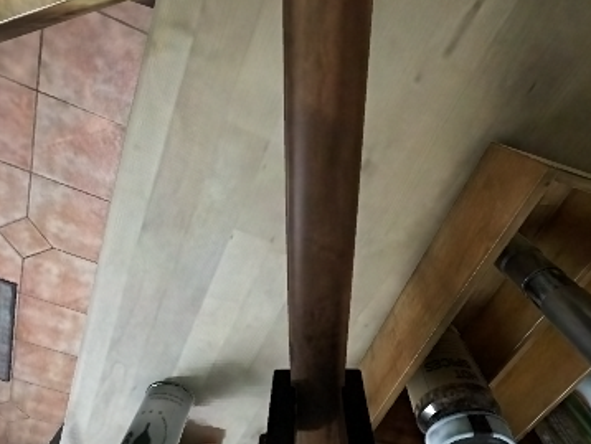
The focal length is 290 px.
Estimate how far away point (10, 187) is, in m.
1.24
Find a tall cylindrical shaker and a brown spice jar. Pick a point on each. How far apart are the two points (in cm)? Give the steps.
Tall cylindrical shaker: at (156, 438), depth ~ 25.6 cm
Brown spice jar: at (443, 378), depth ~ 19.7 cm
Gap in the image plane ~ 24.7 cm
Depth gap = 25.6 - 19.7 = 5.9 cm
Distance = sqrt(gap in the image plane**2 + depth gap**2) = sqrt(24.7**2 + 5.9**2) = 25.4 cm
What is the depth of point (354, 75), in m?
0.05
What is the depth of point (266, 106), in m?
0.19
